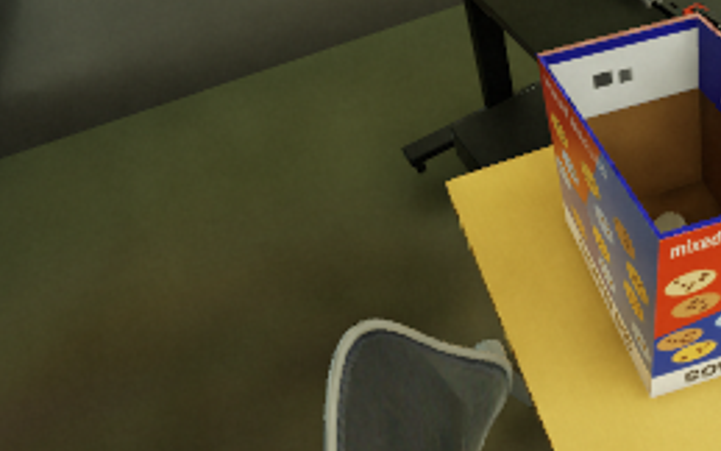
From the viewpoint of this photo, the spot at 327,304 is 2.14 m away.
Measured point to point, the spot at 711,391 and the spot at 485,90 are 1.64 m apart.
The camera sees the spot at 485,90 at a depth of 2.22 m.
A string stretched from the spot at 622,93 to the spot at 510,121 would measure 1.38 m.
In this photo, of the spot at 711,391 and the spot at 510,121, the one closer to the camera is the spot at 711,391.
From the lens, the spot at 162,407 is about 2.07 m away.
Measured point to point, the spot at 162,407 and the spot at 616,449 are 1.62 m apart.
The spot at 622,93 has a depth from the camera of 0.72 m.
